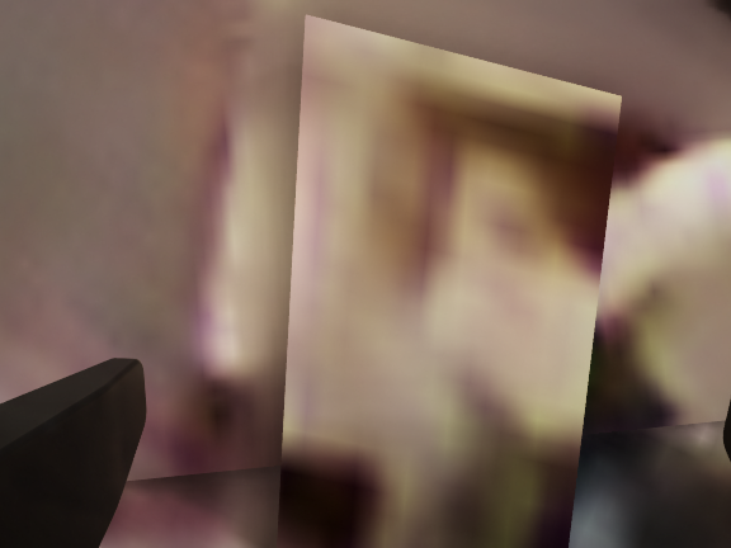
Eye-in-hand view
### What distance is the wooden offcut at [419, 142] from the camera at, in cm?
14.1 cm.

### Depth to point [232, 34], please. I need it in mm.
161 mm.

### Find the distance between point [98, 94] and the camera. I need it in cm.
16.0 cm.

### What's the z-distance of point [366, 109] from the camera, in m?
0.142 m.

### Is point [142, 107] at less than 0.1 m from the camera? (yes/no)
No.

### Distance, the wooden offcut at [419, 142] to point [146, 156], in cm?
6.1 cm.

